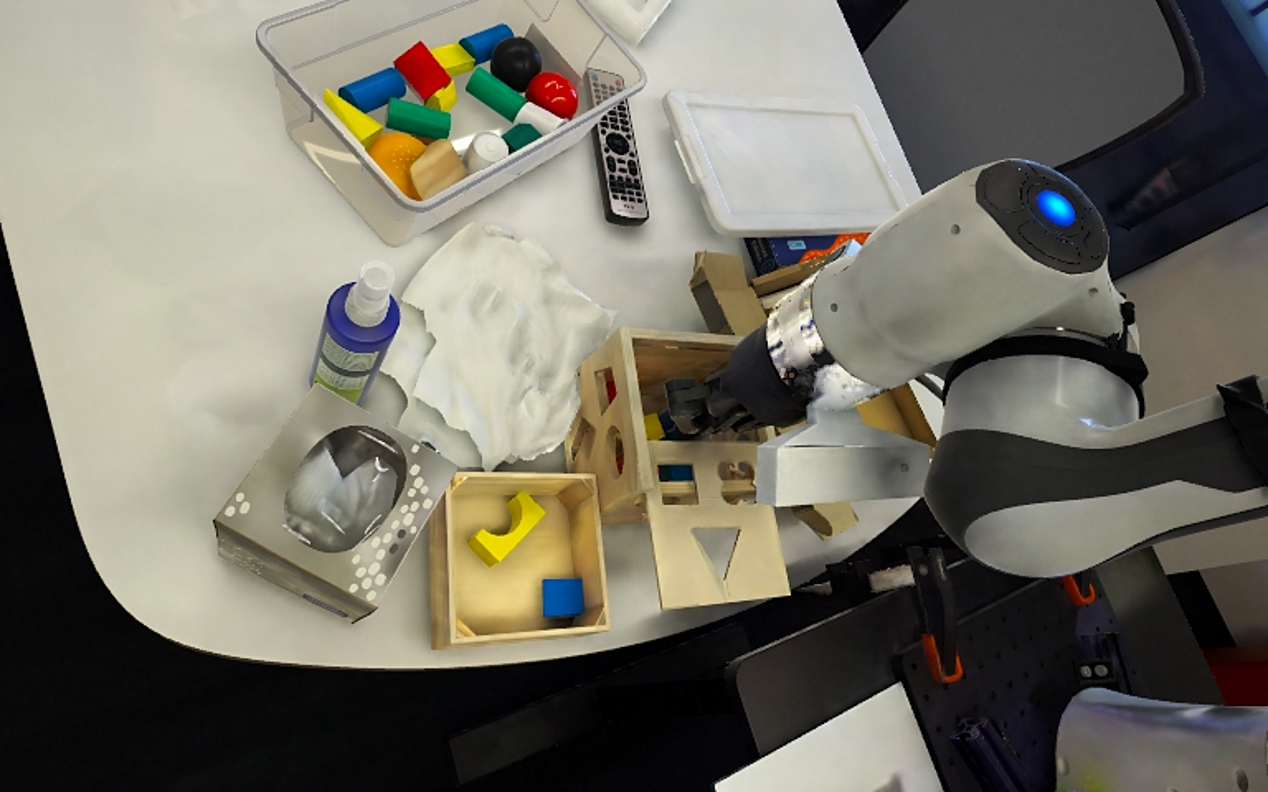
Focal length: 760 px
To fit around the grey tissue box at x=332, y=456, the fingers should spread 11.1cm.
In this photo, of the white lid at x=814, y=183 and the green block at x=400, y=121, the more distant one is the white lid.
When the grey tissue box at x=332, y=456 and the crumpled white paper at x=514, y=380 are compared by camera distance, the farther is the crumpled white paper.
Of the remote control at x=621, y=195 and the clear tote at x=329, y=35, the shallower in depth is the clear tote.
